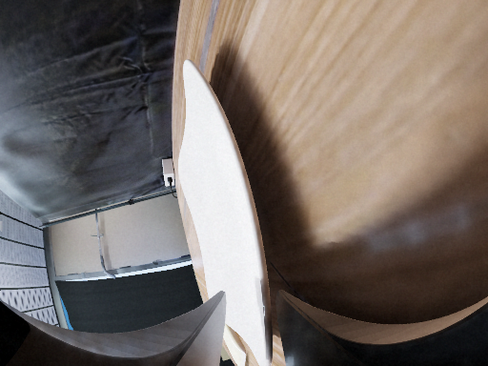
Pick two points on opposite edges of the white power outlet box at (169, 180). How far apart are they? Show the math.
True size ≈ 16.0 cm
Opposite edges: (167, 159), (172, 196)
Size in pixels = sqrt((172 - 167)^2 + (196 - 159)^2) = 37 px
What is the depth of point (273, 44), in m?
0.08
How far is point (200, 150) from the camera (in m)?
0.20
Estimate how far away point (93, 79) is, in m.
0.38
